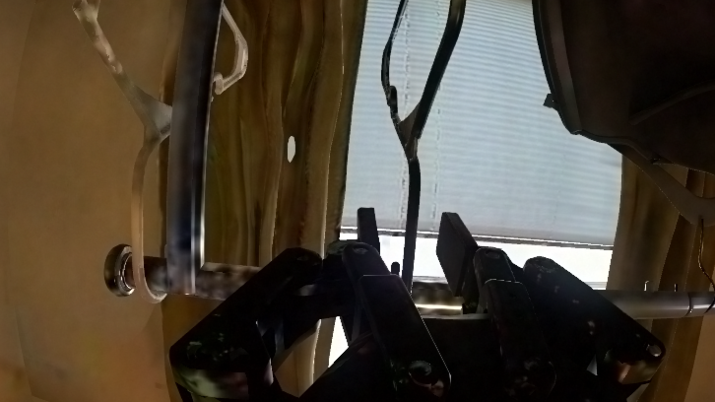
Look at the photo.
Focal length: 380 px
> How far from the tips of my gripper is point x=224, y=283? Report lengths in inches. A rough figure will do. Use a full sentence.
The gap between the jaw tips and point x=224, y=283 is about 4 in.
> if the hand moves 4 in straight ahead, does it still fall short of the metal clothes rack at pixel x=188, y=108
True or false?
False
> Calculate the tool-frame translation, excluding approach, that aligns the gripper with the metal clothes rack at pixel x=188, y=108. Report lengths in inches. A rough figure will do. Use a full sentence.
Aligning the claw with the metal clothes rack at pixel x=188, y=108 in the gripper's own frame takes 5 in to the left and 2 in up.
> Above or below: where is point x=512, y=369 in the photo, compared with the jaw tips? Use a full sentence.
Point x=512, y=369 appears below the jaw tips in the photo.
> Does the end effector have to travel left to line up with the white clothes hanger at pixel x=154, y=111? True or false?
True
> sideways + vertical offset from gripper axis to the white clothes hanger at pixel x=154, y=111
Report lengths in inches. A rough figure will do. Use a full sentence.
To center the white clothes hanger at pixel x=154, y=111 on the tool axis, the gripper moves 5 in to the left and 2 in up.
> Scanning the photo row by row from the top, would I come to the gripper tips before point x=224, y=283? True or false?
True.
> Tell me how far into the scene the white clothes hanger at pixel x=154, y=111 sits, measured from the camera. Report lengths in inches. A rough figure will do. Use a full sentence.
From the look of it, the white clothes hanger at pixel x=154, y=111 is 8 in from the camera.
